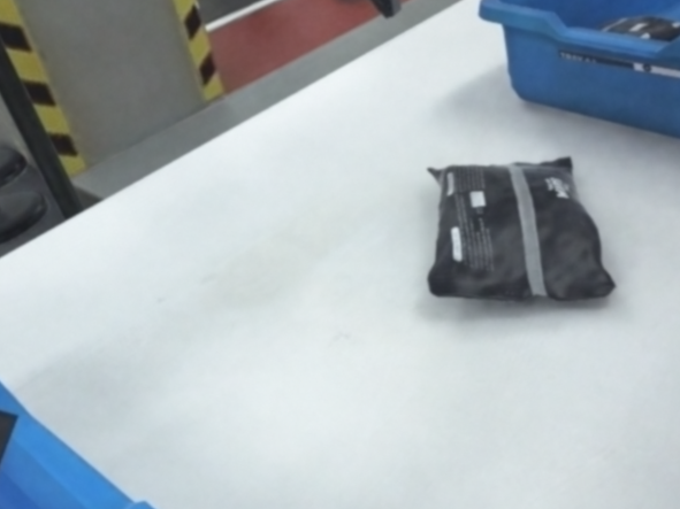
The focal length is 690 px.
| the black packet at [504, 229] to the spot at pixel [353, 103] dist | 271mm |
| the black packet at [504, 229] distance to camera | 352mm |
| distance from camera to the spot at pixel [651, 494] | 251mm |
| distance to the spot at pixel [353, 103] minus distance to the spot at pixel [344, 446] | 292mm |
| distant one of the spot at pixel [158, 313], the spot at pixel [514, 401] | The spot at pixel [158, 313] |
| the spot at pixel [37, 311] depth from viewpoint | 420mm |
| the spot at pixel [230, 208] distance from viewpoint | 479mm |
| point-to-point distance the spot at pixel [158, 313]–the spot at pixel [651, 494] | 266mm |
